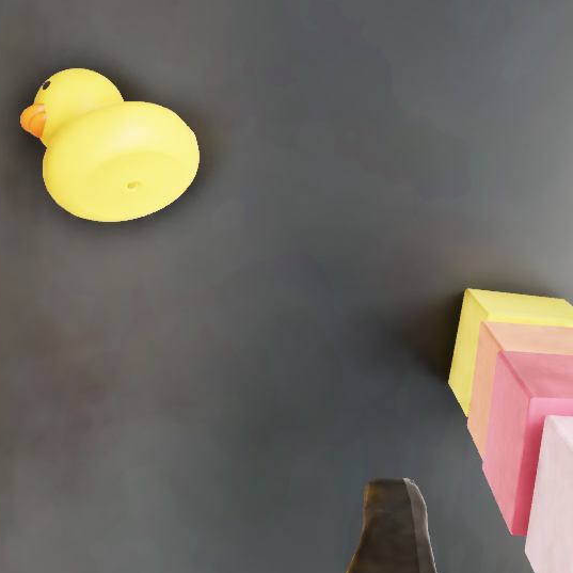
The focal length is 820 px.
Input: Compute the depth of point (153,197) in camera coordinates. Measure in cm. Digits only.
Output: 26.0
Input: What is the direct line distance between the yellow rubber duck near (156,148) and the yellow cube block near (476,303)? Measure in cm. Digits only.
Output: 11.1
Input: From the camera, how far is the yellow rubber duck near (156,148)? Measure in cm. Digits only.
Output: 23.9
